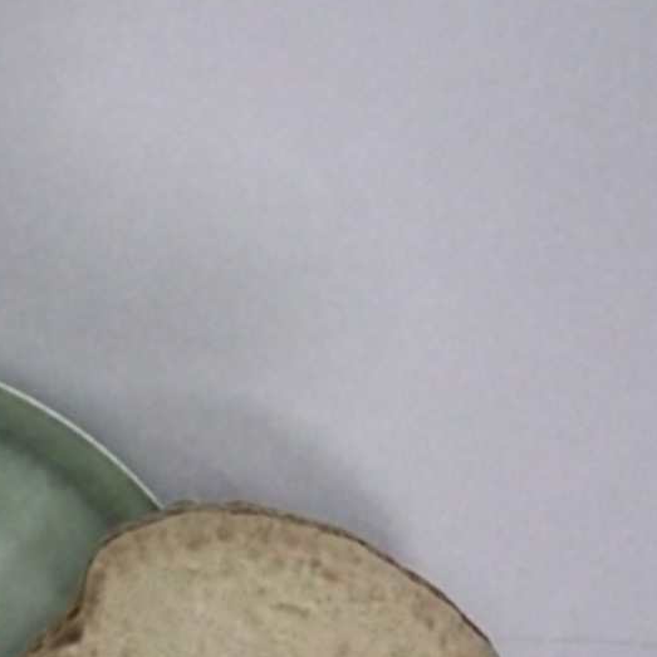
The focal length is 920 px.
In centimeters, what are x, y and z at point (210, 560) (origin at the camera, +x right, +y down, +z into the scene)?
(-2.2, 4.3, 16.5)

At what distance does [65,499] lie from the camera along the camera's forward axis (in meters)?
0.190

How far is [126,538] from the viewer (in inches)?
6.37

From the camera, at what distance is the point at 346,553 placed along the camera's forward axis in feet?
0.559

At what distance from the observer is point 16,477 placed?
0.187 metres

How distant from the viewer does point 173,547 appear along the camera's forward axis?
163 millimetres

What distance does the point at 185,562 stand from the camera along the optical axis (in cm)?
16.4

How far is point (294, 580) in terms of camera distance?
168mm

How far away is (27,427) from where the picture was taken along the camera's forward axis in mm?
180

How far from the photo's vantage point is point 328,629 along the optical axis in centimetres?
16.9
